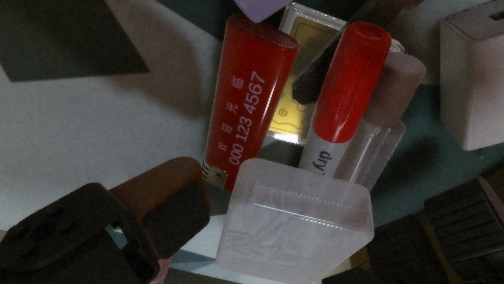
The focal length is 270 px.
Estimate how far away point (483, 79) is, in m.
0.085
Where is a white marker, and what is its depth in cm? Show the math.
Position in the image: (313, 152)
Edge pixels: (304, 146), (340, 161)
Apparent span = sqrt((340 - 304)^2 + (161 - 146)^2) = 39 px
Real span: about 1.6 cm
Distance = focal length * real span / apparent span = 270 * 1.6 / 39 = 11.1 cm
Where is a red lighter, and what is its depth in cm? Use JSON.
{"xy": [257, 64], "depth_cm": 8.3}
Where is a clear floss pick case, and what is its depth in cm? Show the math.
Position in the image: (319, 213)
Edge pixels: (227, 210), (365, 245)
Apparent span = sqrt((365 - 227)^2 + (245 - 210)^2) = 142 px
Real span: about 5.5 cm
Distance = focal length * real span / apparent span = 270 * 5.5 / 142 = 10.5 cm
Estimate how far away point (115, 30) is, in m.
0.094
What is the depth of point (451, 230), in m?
0.100
